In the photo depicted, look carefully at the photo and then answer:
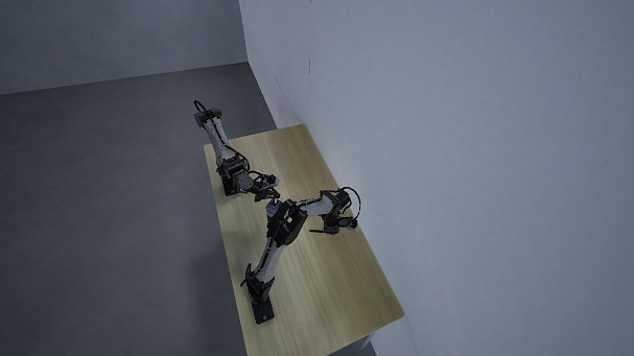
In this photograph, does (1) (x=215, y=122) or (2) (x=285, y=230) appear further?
(1) (x=215, y=122)

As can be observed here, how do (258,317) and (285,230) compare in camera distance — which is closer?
(285,230)

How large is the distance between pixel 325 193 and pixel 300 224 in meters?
0.22

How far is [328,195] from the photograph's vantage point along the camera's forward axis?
121.2cm

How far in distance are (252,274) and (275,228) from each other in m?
0.24

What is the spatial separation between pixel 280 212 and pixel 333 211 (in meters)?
0.26

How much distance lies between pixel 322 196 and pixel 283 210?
17.8 cm

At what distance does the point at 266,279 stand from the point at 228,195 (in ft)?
1.84

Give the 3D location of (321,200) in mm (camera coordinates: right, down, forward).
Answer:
(16, 85, 1145)

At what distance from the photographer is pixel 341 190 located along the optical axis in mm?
1306

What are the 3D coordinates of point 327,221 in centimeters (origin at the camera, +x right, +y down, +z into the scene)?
(4.5, 18.5, 130.9)

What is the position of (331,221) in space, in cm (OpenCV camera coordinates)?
(6.2, 18.4, 130.1)

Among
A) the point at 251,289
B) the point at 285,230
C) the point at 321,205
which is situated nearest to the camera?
the point at 285,230

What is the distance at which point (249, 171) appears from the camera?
4.062 ft

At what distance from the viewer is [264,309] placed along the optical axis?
1225mm

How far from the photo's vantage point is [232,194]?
155.8 cm

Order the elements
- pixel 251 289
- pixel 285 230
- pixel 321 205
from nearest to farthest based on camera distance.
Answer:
pixel 285 230, pixel 321 205, pixel 251 289

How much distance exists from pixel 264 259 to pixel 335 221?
1.170ft

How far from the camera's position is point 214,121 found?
1.29 metres

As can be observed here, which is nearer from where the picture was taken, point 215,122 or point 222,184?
point 215,122

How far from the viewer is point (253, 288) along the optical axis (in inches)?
47.28

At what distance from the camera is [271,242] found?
1.04 meters

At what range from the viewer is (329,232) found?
132.3 centimetres
